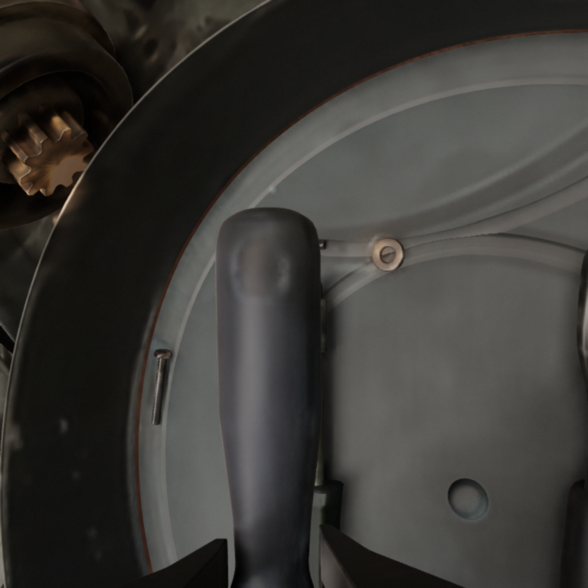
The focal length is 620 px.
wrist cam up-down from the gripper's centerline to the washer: Up: 6.7 centimetres
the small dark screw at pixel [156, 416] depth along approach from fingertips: 13.0 centimetres
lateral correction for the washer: Right
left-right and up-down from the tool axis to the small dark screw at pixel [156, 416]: Left: 5.7 centimetres, then down: 1.2 centimetres
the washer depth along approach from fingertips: 8.5 centimetres
